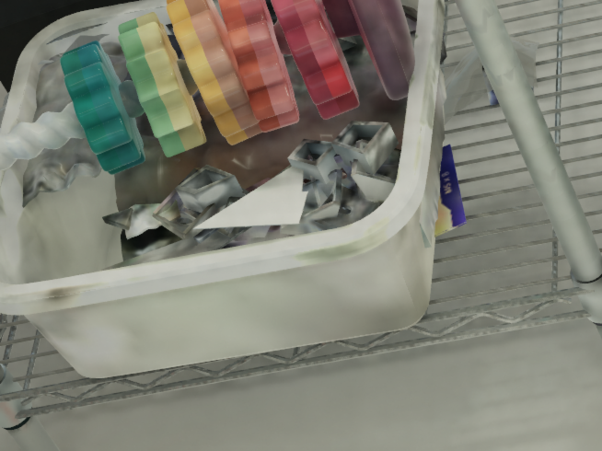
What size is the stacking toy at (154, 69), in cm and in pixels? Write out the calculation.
Physical span ≈ 10.8 cm
Endpoints: (135, 18), (185, 150)
Apparent span = sqrt((185 - 135)^2 + (150 - 18)^2) = 141 px
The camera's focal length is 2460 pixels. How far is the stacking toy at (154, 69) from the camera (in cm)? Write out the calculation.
Distance from the camera = focal length * physical span / apparent span = 2460 * 10.8 / 141 = 188.4 cm
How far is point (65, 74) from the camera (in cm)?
184.2
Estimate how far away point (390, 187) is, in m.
1.788
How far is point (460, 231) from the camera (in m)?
2.107
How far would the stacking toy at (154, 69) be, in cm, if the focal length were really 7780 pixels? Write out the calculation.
Distance from the camera = focal length * physical span / apparent span = 7780 * 10.8 / 141 = 595.9 cm
